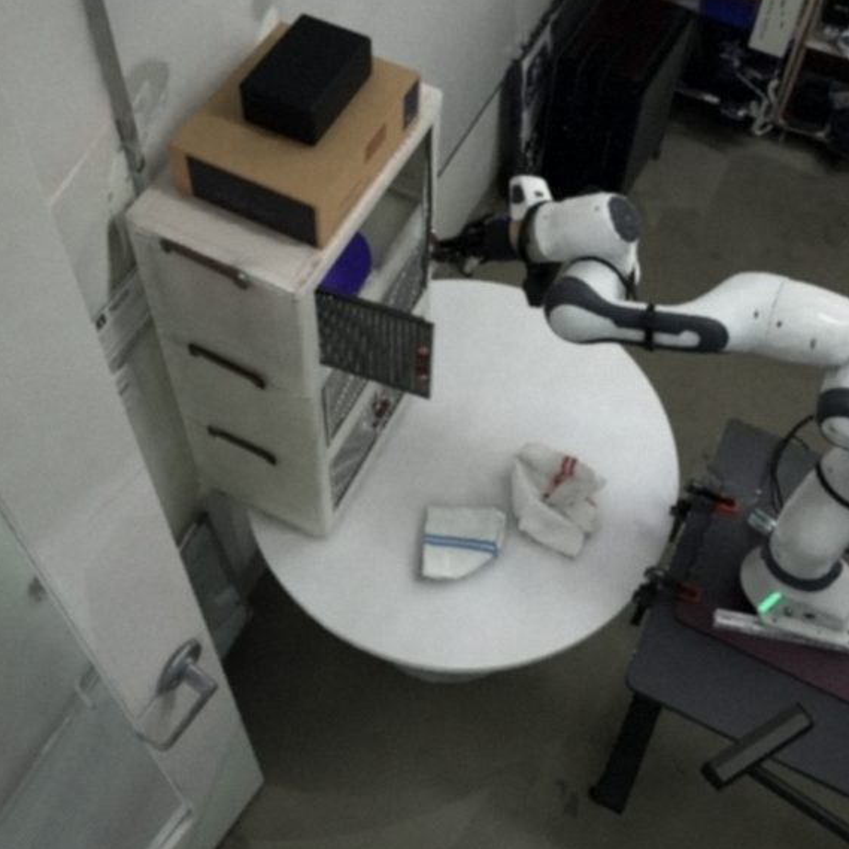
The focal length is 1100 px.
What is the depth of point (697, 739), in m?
2.704
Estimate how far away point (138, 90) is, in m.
1.549
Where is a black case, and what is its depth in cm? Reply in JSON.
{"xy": [312, 57], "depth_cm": 157.6}
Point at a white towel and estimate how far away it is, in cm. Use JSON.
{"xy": [563, 505], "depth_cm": 221.0}
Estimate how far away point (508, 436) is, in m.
2.349
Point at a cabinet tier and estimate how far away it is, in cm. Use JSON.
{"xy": [230, 394], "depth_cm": 188.7}
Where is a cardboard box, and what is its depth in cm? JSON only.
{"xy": [302, 194], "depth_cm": 151.9}
